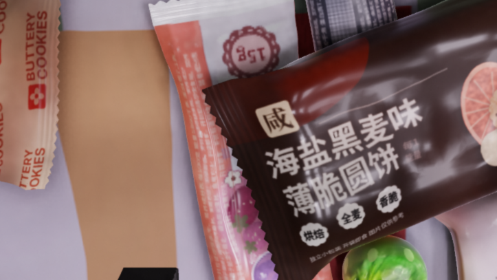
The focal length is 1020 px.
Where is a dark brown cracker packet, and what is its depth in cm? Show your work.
Pixel: (426, 103)
Opposite edges: (411, 15), (486, 196)
Apparent span = sqrt((486 - 411)**2 + (196 - 15)**2) = 196 px
True span ~ 5.5 cm
Depth = focal length * true span / apparent span = 1020 * 5.5 / 196 = 28.6 cm
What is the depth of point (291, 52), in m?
0.286
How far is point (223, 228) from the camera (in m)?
0.299
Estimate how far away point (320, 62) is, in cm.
26.4
